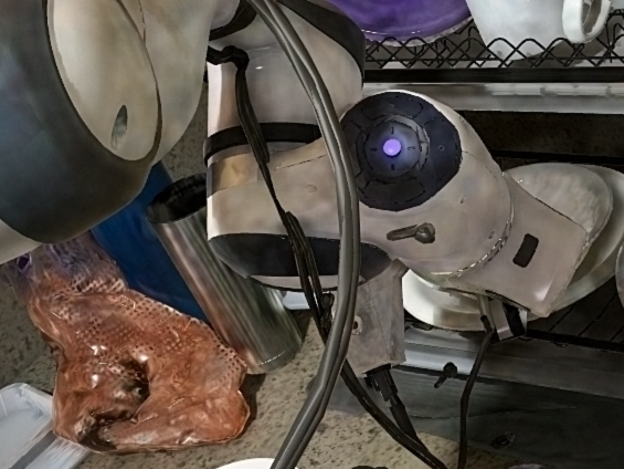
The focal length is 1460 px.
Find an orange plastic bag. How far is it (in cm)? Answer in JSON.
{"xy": [171, 384], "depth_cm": 134.8}
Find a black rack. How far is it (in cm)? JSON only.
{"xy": [588, 333], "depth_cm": 119.9}
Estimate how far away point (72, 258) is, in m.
1.33
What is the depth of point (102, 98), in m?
0.47
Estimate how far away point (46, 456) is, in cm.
139.9
